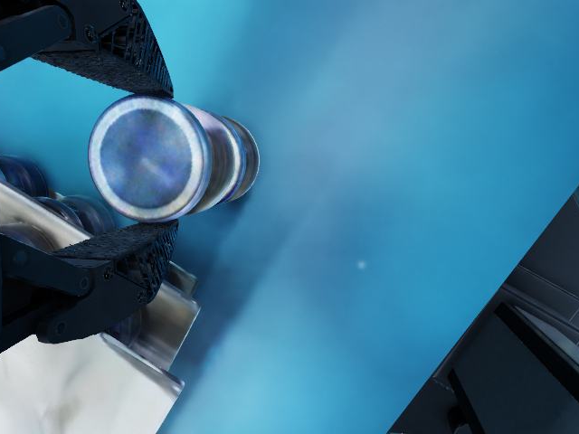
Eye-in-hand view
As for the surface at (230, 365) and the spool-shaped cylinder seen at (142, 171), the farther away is the surface at (230, 365).
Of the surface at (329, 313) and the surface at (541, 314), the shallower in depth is the surface at (329, 313).
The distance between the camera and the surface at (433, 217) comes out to 9.6 inches.
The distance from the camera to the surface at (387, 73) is 9.3 inches.
